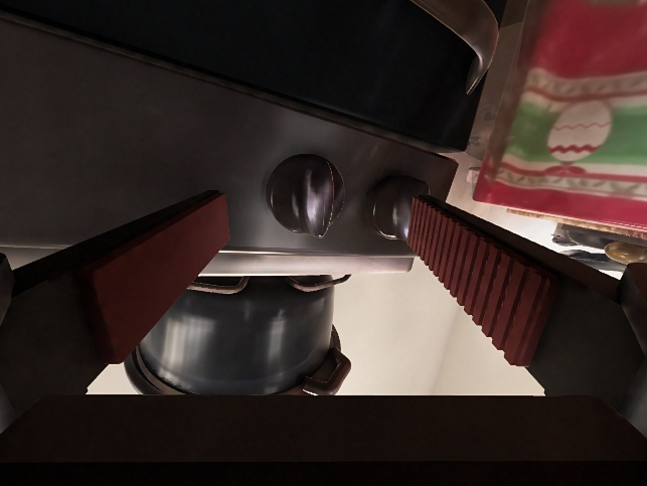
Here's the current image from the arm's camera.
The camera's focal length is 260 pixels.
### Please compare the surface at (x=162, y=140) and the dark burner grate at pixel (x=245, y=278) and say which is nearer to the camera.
The surface at (x=162, y=140).

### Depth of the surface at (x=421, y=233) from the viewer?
Its depth is about 10.2 cm.

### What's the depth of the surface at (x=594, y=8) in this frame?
42.9 cm.

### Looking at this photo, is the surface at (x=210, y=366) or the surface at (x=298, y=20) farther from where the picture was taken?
I think the surface at (x=210, y=366).

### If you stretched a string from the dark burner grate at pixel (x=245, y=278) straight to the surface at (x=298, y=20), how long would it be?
roughly 19.7 cm

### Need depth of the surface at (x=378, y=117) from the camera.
The camera is 15.7 cm from the surface at (x=378, y=117).

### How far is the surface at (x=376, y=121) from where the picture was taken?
15.9 cm from the camera.

